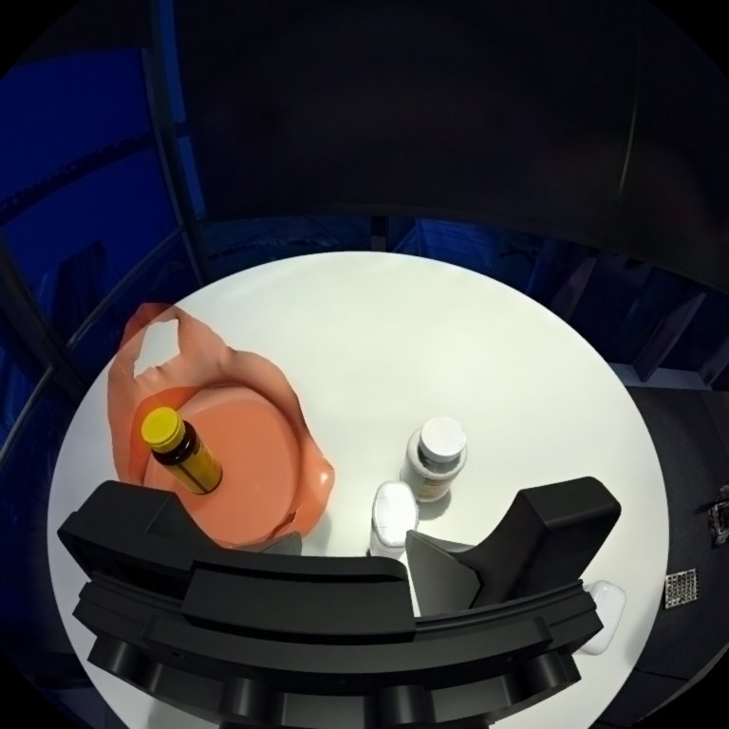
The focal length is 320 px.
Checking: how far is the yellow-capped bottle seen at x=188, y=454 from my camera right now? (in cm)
24.7 cm
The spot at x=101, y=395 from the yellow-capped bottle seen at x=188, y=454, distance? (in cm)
29.7 cm
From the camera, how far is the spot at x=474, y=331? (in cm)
49.1 cm
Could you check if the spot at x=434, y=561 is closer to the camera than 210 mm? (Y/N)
Y
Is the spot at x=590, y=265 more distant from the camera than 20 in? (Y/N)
Y
